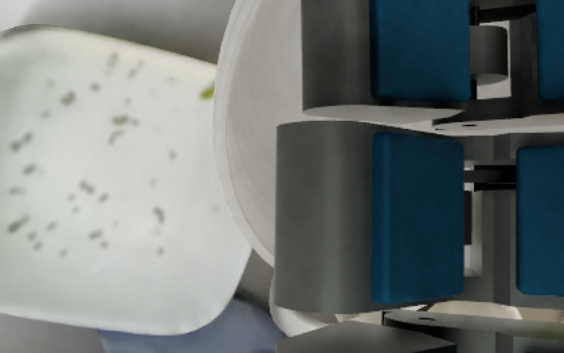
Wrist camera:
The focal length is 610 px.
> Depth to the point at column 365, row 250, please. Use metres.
~0.078 m
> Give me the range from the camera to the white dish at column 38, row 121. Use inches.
~11.6 in
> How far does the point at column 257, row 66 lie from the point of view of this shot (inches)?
~5.9 in
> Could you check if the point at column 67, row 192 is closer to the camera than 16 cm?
no
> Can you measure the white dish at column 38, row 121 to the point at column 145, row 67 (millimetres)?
~64 mm
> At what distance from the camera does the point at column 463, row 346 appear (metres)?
~0.097 m
